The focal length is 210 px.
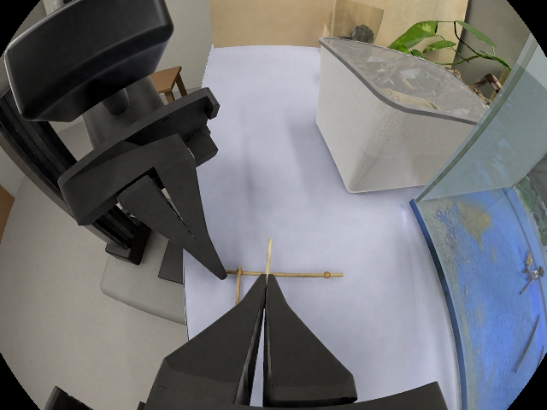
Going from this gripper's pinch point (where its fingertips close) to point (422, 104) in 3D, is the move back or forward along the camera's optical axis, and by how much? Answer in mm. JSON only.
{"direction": "forward", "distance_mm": 82}

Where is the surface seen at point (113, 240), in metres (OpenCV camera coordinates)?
(-0.498, 0.110, 0.530)

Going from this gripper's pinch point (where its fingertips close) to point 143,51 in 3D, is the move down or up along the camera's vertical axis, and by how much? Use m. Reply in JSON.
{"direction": "up", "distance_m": 0.077}

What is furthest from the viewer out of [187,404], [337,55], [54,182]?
[54,182]

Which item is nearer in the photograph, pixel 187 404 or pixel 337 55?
pixel 187 404

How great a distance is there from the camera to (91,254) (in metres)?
0.845

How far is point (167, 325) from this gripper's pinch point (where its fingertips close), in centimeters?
88.2

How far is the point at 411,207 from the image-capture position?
17.5 centimetres

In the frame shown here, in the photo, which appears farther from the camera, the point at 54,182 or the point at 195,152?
the point at 54,182

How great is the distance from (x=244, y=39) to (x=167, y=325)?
40.00 inches

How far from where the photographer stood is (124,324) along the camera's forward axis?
0.694 metres

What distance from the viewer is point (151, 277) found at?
0.641 m

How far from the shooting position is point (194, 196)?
10.3 centimetres

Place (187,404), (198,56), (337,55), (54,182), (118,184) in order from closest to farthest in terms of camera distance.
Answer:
(187,404) → (118,184) → (337,55) → (54,182) → (198,56)

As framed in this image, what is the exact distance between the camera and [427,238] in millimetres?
154

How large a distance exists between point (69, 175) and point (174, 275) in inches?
26.32

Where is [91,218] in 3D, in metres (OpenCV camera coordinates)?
(-0.094, 0.007, 0.082)

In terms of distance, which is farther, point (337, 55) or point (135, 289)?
point (135, 289)

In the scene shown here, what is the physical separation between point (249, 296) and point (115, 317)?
1.069 meters

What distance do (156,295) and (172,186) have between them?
697mm

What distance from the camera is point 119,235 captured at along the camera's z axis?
21.27 inches

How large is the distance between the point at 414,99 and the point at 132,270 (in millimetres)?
903

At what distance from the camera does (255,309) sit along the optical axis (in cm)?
6.9

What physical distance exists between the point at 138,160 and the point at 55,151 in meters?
0.467

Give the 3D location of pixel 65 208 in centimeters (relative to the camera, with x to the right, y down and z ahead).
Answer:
(-55.0, 1.0, 37.5)

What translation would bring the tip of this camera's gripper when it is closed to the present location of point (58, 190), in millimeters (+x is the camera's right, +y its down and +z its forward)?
(-481, -74, 196)
